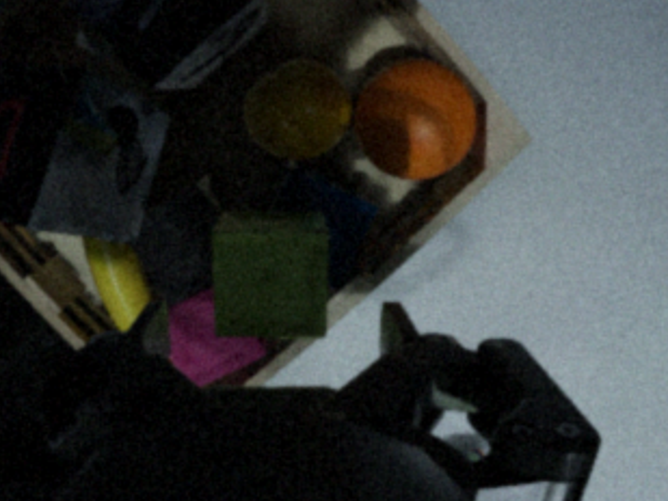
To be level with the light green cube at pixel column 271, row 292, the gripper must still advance 0.046 m.
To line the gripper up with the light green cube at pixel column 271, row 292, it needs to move 0.003 m left.
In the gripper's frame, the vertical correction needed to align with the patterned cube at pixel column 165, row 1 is 0.138 m up.
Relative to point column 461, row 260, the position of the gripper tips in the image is lower.
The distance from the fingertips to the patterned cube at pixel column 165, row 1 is 0.164 m.
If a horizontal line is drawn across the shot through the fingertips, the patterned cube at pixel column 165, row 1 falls above it.
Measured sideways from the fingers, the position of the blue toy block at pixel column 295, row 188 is 0.009 m right.
